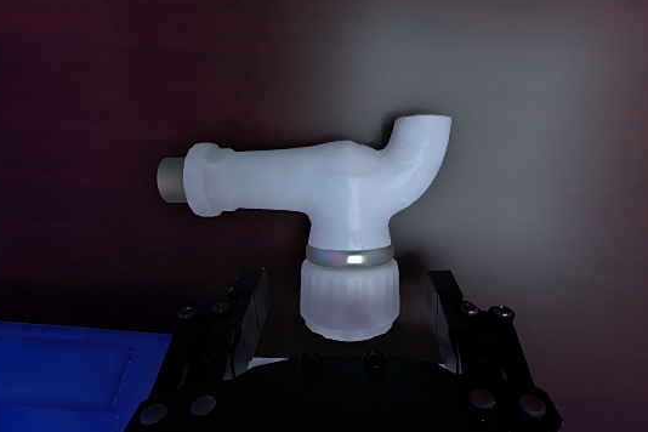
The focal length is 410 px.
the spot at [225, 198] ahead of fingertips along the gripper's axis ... 6 millimeters
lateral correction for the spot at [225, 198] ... 44 millimeters to the left
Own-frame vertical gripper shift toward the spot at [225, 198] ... up
